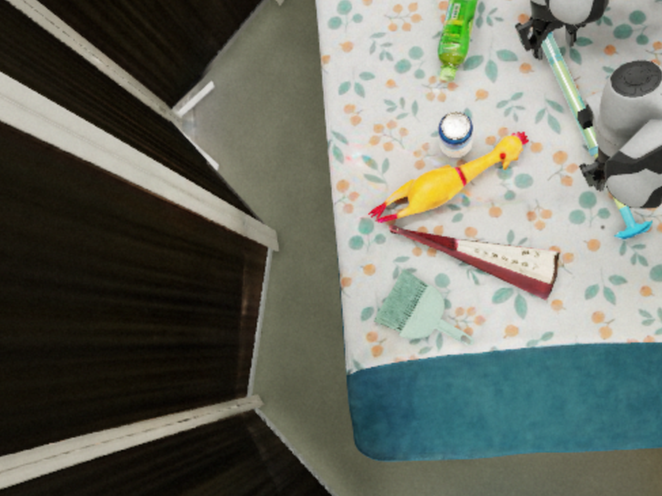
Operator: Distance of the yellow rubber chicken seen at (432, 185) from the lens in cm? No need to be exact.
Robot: about 136 cm
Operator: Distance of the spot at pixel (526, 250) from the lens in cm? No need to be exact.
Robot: about 138 cm
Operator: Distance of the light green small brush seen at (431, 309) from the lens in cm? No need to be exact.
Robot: about 140 cm
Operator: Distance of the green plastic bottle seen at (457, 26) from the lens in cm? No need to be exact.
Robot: about 140 cm
